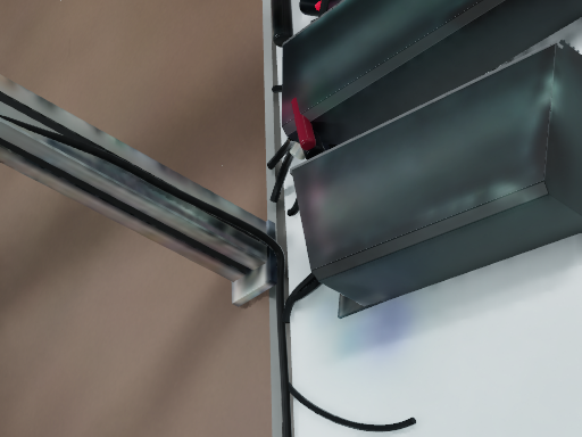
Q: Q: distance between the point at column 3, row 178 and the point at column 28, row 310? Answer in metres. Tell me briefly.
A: Roughly 0.21 m in a straight line.
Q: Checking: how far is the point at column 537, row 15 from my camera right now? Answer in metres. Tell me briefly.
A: 1.07 m.
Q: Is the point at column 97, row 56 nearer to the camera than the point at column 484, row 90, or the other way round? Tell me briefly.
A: The point at column 484, row 90, by the look of it.
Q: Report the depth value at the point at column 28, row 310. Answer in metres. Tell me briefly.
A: It's about 1.46 m away.
